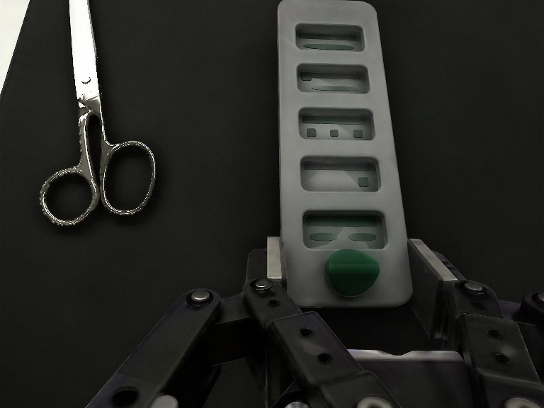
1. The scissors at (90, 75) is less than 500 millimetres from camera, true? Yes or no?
yes
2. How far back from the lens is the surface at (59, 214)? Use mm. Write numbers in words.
one hundred eighty-four millimetres
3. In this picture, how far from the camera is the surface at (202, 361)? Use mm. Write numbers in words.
one hundred fourteen millimetres
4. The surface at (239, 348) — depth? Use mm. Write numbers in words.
one hundred seventeen millimetres
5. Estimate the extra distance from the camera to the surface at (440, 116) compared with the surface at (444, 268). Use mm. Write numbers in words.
sixty-four millimetres
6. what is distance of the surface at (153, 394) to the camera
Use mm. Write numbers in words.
eighty-one millimetres
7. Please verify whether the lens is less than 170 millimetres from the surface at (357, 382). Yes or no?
yes
